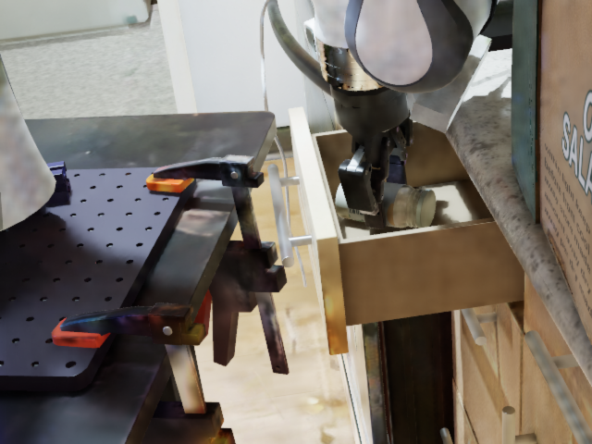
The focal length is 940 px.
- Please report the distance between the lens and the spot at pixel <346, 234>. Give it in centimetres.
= 100.2
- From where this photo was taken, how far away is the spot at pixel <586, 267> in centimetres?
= 57.3
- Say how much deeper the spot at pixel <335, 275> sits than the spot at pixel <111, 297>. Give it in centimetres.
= 12.6
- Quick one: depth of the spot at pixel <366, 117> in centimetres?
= 89.5
